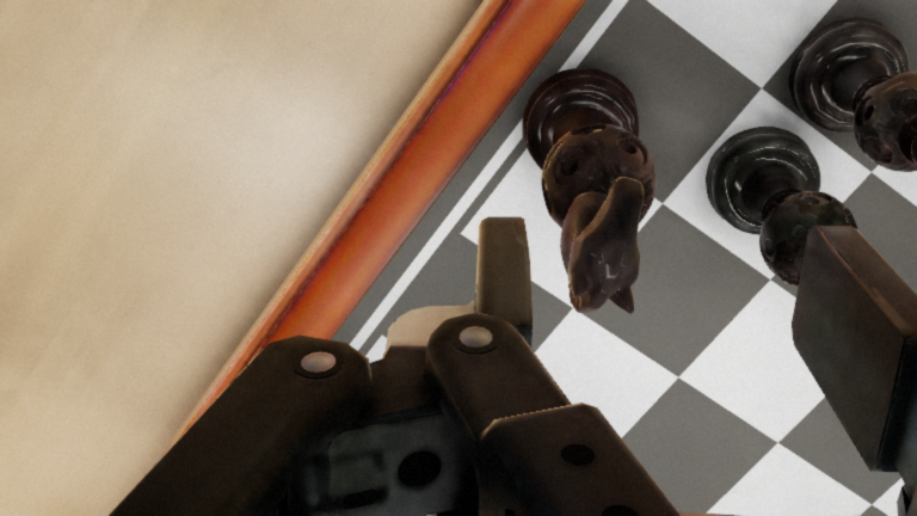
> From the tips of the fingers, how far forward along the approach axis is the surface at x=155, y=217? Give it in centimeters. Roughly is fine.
12
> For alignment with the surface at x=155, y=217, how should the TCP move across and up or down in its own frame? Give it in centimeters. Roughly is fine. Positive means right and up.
-13, -5
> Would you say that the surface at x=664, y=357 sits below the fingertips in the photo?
yes
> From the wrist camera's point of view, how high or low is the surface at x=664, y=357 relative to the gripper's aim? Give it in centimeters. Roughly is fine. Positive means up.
-8
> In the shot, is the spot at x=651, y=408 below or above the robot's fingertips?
below
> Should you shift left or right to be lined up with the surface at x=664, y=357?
right
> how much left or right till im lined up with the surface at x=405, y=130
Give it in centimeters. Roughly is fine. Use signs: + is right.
-5
